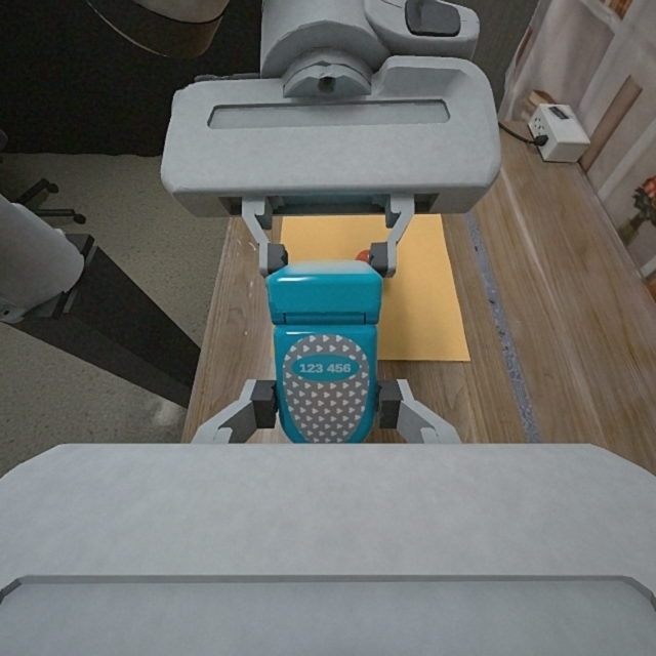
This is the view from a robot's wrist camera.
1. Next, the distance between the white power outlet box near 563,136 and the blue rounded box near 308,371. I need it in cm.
80.6 cm
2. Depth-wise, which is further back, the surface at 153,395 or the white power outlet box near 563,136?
the surface at 153,395
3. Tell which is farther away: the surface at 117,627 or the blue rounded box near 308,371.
the blue rounded box near 308,371
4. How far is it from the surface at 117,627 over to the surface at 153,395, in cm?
143.8 cm
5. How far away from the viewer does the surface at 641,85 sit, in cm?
49.7 cm
